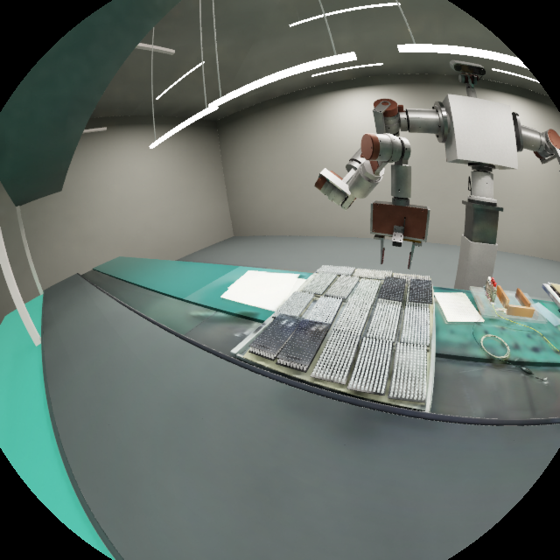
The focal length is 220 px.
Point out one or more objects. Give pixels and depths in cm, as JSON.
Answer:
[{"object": "white paper", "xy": [268, 284], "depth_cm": 85.0}, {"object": "rectangular panel", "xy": [416, 293], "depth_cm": 53.8}, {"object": "beige board", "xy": [373, 396], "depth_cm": 32.4}]

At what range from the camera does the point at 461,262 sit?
29.67 inches

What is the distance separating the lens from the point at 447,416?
23.7 cm

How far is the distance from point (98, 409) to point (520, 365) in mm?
948

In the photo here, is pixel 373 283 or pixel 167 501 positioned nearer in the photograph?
pixel 167 501

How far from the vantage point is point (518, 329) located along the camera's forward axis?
1.178 feet

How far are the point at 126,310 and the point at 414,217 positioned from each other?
1.007 meters

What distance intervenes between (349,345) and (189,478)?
1.255 ft

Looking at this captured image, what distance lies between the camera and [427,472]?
0.172m

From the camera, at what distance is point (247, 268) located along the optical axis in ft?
3.517

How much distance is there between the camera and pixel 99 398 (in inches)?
13.24

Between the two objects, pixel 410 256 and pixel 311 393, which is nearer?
pixel 311 393

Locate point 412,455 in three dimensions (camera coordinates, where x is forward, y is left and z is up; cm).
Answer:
(20.4, -18.2, -24.1)

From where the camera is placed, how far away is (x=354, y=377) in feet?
1.192

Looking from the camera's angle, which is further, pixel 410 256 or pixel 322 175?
pixel 322 175

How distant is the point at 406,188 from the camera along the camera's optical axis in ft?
1.447

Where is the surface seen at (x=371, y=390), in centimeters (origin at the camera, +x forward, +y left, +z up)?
(32.9, -15.6, -18.9)

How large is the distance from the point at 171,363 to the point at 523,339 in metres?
0.902
